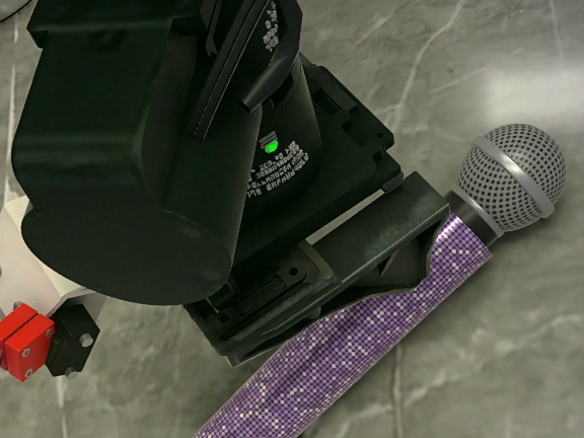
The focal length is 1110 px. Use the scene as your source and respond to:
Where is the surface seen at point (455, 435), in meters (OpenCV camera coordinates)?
(0.079, 0.104, 0.533)

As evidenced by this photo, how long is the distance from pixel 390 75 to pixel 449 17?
0.04 meters

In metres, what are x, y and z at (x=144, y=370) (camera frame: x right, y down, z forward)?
(-0.078, 0.080, 0.586)

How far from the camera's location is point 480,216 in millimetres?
520

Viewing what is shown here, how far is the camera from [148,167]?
272mm

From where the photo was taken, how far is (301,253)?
40.2 cm

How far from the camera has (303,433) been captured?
55.3 cm

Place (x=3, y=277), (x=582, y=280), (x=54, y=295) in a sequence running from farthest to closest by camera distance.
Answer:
1. (x=582, y=280)
2. (x=3, y=277)
3. (x=54, y=295)

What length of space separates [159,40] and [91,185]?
42mm

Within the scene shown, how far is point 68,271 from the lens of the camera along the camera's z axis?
31.7 cm

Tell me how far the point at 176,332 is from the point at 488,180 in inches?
7.29

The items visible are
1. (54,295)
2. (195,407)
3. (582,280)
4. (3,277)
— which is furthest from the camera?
(195,407)

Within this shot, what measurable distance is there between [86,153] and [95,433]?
1.123 feet

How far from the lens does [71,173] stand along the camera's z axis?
27.4 cm

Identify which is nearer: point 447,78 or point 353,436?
point 353,436

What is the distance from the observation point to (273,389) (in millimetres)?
524

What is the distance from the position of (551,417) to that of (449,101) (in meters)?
0.17

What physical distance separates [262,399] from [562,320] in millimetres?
149

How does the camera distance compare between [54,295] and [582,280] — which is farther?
[582,280]

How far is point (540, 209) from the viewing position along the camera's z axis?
51.9 cm

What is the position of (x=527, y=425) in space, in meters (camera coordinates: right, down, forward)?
(0.111, 0.098, 0.526)

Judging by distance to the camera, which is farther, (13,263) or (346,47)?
(346,47)

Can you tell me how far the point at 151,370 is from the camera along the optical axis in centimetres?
58.5
